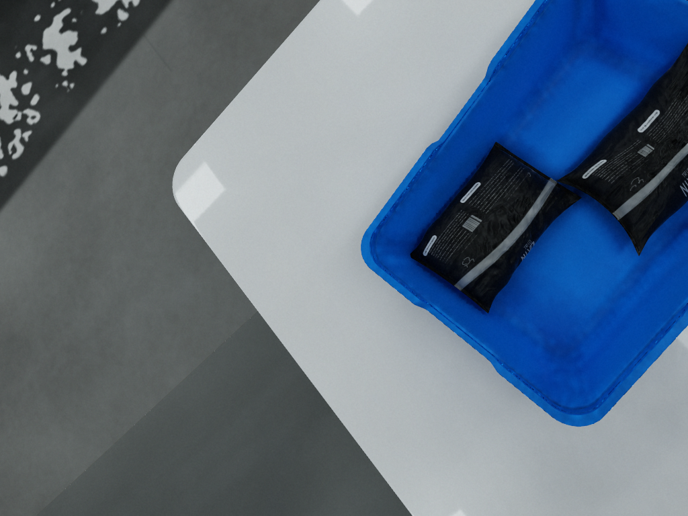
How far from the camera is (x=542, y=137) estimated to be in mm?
443

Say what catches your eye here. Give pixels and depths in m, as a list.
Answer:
- black packet (480, 228): 0.411 m

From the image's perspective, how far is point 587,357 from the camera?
397 mm

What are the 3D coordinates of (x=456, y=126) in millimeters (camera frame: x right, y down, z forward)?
(99, -116, 406)

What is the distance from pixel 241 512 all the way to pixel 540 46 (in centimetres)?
141.6

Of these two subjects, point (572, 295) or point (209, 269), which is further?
point (209, 269)

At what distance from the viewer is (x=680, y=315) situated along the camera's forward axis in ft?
1.10

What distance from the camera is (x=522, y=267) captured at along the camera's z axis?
44.2 centimetres

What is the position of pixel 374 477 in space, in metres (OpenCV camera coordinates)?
(0.081, 0.582, 1.225)

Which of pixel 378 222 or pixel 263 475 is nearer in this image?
pixel 378 222

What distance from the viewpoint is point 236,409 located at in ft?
4.55

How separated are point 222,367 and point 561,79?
48.79 inches

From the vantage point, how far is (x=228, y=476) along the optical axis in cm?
138.1

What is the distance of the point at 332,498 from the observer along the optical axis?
4.138 feet

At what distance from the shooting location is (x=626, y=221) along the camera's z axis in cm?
39.2

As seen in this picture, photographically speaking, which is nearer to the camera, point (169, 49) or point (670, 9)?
point (670, 9)

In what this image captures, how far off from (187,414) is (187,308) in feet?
1.09

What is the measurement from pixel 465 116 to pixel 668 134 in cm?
15.7
